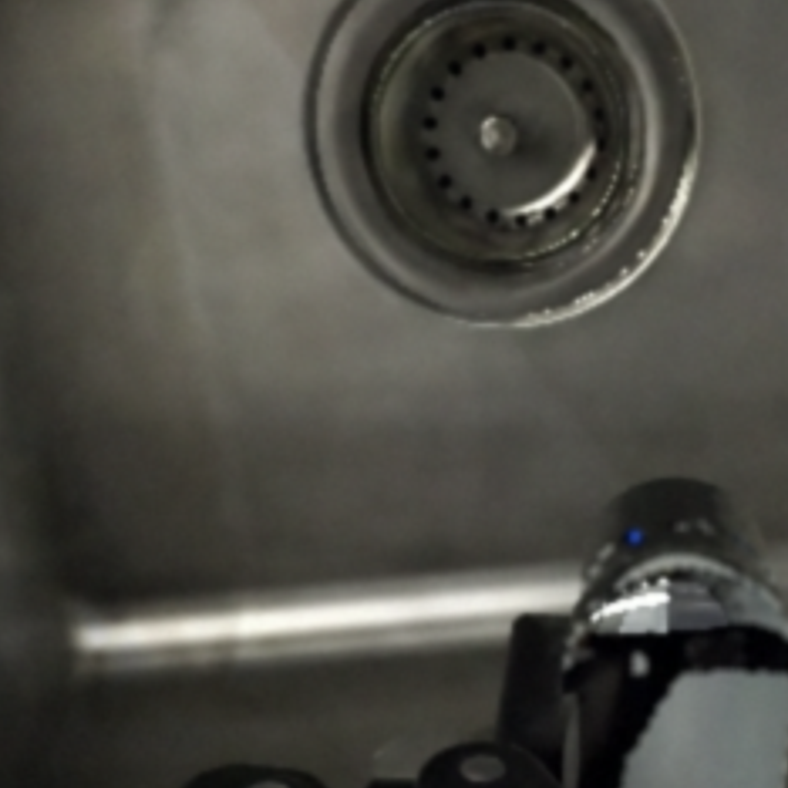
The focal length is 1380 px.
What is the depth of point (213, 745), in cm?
42.4
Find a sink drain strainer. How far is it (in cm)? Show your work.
Pixel: (506, 112)
Edge pixels: (371, 131), (628, 131)
Apparent size = 628 − 371 = 257 px
Actual size ≈ 7.9 cm
Distance from the camera = focal length × actual size / apparent size = 1380 × 7.9 / 257 = 42.4 cm
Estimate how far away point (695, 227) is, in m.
0.424
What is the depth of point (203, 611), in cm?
46.0
